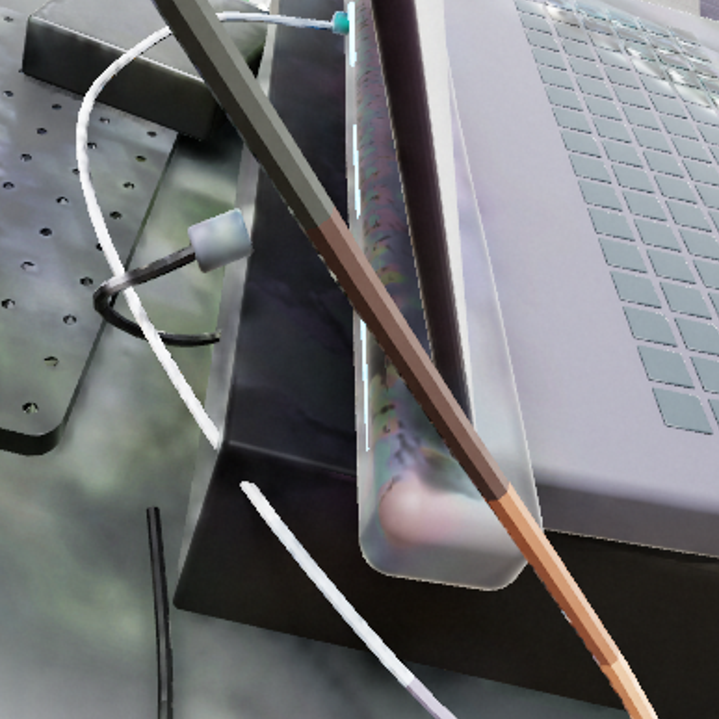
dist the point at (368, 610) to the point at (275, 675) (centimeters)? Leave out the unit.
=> 3.9
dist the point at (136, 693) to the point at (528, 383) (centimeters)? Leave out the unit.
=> 15.5
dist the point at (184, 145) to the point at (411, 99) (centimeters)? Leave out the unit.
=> 38.3
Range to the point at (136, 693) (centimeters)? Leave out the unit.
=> 29.1
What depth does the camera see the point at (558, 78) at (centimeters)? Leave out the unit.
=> 42.7
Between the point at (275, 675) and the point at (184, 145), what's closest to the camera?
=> point at (275, 675)
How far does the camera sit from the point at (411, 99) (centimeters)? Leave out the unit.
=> 15.3
